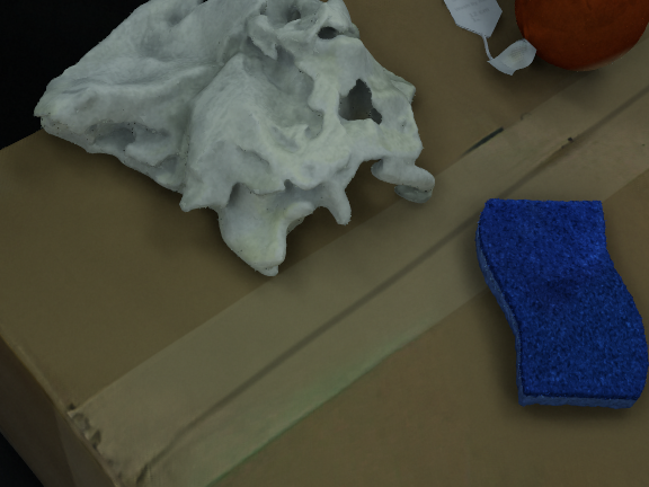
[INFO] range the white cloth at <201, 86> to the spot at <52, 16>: 17.2 inches
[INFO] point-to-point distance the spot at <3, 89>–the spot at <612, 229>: 21.0 inches
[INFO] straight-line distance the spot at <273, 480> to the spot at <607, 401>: 6.7 inches
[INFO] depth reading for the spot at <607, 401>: 20.1 inches
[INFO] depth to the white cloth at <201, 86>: 20.9 inches
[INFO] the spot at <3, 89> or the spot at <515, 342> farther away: The spot at <3, 89>
